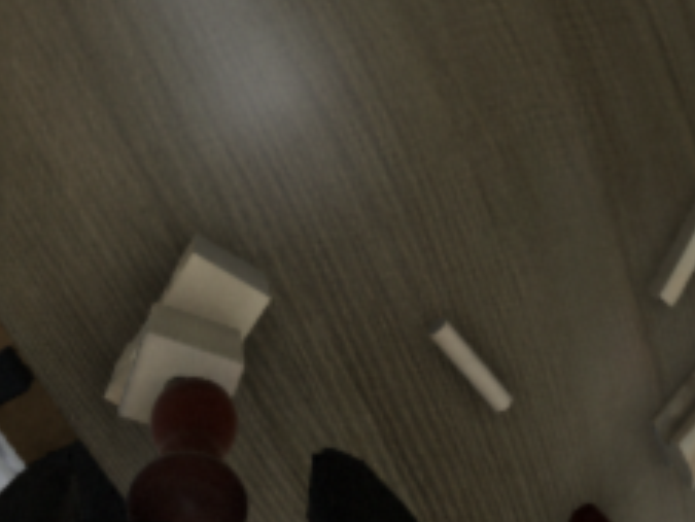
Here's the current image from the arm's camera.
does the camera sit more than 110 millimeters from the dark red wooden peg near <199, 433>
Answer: Yep.
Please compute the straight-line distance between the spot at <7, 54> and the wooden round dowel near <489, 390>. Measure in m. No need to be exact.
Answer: About 0.22 meters.
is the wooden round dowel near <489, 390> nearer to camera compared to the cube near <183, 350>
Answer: Nope.
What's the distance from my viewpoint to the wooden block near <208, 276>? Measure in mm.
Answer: About 204 millimeters.
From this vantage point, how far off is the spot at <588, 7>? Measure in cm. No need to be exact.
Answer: About 24 centimeters.
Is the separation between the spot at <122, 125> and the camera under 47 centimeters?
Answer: Yep.
